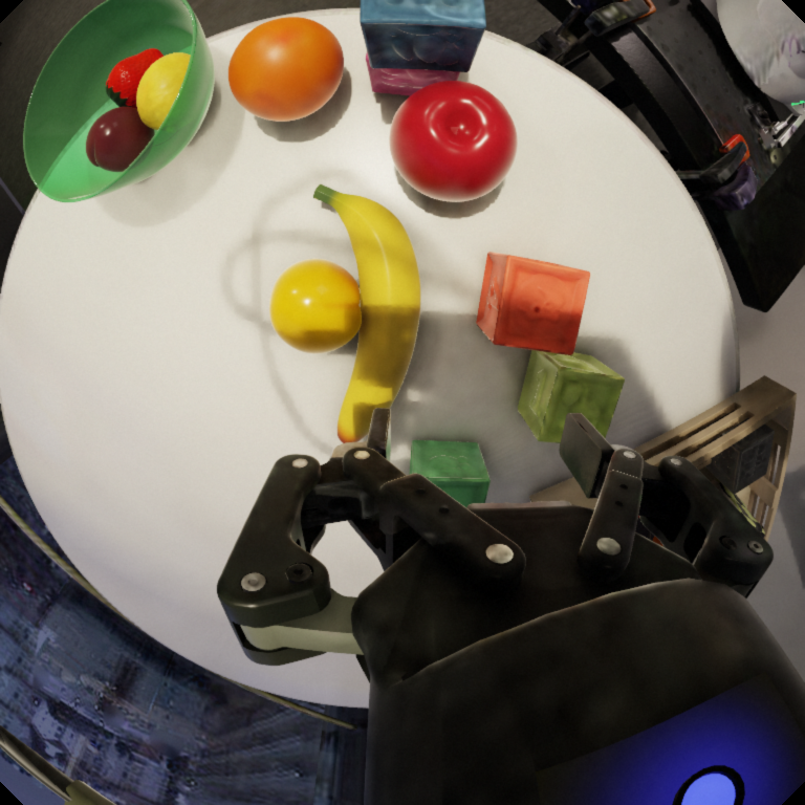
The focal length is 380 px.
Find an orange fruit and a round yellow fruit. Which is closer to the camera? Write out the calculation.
Orange fruit: at (309, 56), depth ≈ 14.0 cm
Round yellow fruit: at (302, 319), depth ≈ 21.0 cm
Depths: 14.0 < 21.0
Closer: orange fruit
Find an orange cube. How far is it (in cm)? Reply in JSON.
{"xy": [524, 320], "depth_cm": 21.3}
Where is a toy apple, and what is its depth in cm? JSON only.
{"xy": [449, 138], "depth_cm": 15.6}
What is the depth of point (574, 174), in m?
0.22
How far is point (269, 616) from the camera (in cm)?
6.4
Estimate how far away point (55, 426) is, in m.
0.30
